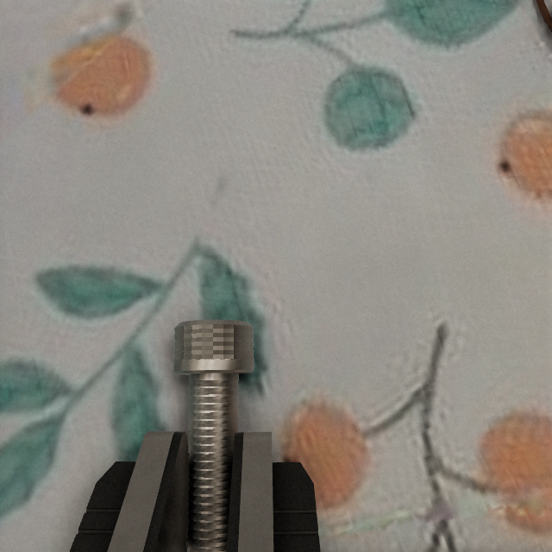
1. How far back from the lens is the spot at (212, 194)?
13.3 cm
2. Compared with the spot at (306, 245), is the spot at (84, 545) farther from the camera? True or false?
false
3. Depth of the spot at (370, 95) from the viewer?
13.9 cm
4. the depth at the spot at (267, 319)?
12.6 cm
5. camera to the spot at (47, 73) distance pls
14.1 cm
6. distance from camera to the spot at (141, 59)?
14.2 cm
